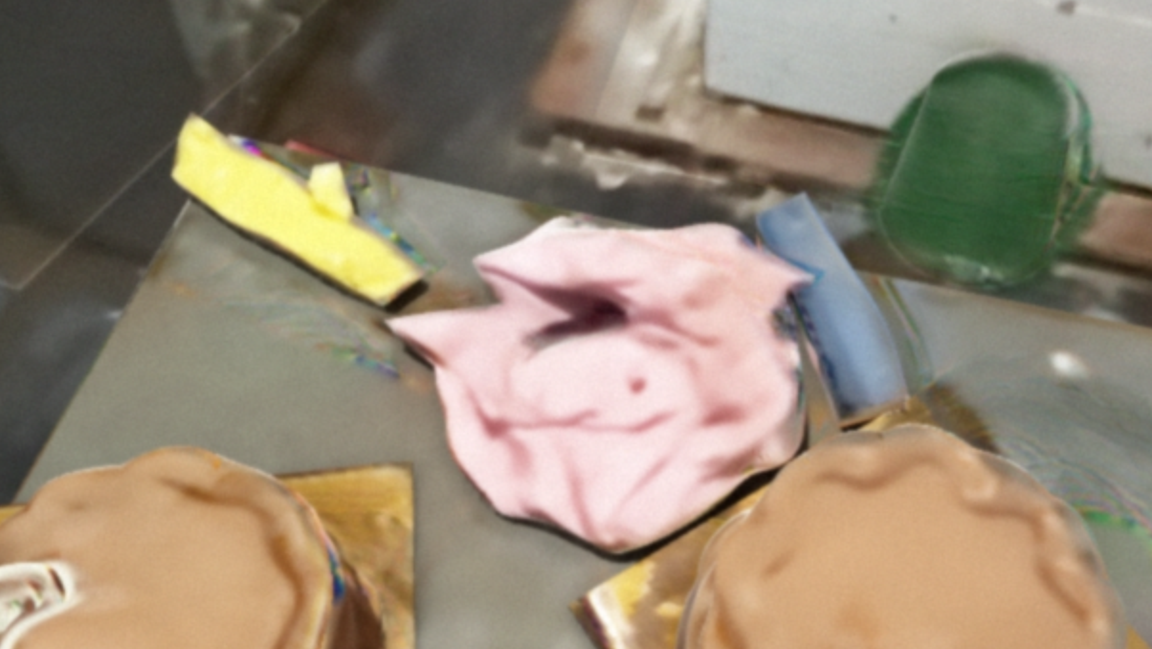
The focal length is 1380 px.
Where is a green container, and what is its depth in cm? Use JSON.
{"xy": [988, 169], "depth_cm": 156.0}
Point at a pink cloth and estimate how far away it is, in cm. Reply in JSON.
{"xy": [594, 433], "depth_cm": 53.0}
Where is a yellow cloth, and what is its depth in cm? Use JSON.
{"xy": [236, 182], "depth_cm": 60.1}
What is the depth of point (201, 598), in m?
0.448
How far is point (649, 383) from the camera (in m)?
0.535
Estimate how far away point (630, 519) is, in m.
0.516
